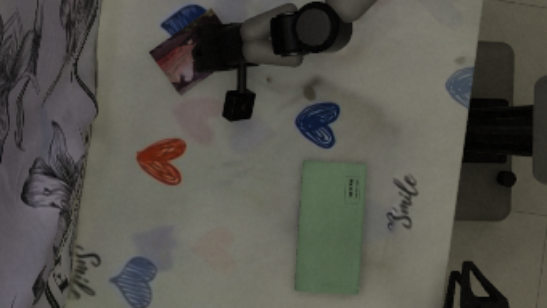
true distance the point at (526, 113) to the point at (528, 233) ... 76cm
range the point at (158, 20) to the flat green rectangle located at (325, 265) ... 49cm
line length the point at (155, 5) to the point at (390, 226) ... 54cm
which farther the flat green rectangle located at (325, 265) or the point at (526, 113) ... the point at (526, 113)
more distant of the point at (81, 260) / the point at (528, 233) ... the point at (528, 233)
